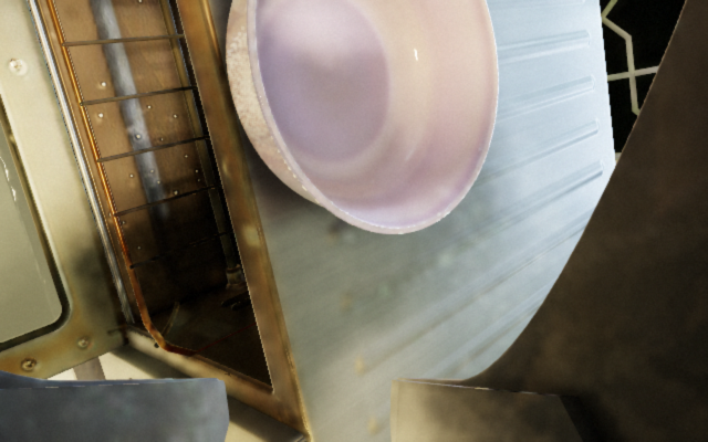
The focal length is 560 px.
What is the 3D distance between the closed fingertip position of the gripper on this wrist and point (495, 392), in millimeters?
82

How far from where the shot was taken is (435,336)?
26.8cm

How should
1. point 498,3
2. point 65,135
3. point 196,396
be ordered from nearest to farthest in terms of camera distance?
point 196,396 → point 498,3 → point 65,135

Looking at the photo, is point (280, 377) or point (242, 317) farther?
point (242, 317)

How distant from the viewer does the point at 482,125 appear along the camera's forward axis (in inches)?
8.85

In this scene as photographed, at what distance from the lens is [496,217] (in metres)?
0.299

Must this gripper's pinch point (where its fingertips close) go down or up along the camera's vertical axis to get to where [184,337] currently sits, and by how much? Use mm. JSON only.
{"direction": "down", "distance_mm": 28}

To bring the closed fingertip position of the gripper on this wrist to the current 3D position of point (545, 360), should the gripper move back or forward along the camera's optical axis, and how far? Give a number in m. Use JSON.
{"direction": "back", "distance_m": 0.083}

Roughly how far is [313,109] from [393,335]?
105 mm

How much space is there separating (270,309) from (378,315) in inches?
2.09

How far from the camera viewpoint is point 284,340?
8.29 inches

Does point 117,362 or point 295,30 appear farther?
point 117,362

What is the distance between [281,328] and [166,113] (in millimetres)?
217

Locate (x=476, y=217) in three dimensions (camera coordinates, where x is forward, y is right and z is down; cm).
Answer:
(28.8, 6.3, -0.2)

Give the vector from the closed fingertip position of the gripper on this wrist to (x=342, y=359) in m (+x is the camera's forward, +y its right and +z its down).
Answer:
(0.112, 0.004, 0.020)

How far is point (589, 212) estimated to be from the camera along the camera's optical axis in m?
0.371

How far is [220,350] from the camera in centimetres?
28.4

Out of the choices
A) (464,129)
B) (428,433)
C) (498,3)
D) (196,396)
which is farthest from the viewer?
(498,3)

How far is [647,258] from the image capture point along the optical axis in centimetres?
2.3

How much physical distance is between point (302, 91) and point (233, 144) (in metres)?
0.033

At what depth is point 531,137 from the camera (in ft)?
1.054

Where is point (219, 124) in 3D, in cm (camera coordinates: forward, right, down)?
(19.8, -4.8, -3.4)

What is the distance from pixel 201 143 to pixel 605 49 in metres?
0.377

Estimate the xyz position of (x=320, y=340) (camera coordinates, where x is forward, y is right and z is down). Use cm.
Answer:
(22.1, -1.3, 4.7)

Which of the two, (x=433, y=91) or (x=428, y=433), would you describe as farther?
(x=433, y=91)

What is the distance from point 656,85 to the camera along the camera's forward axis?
0.022m

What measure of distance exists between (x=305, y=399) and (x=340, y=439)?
0.027 m
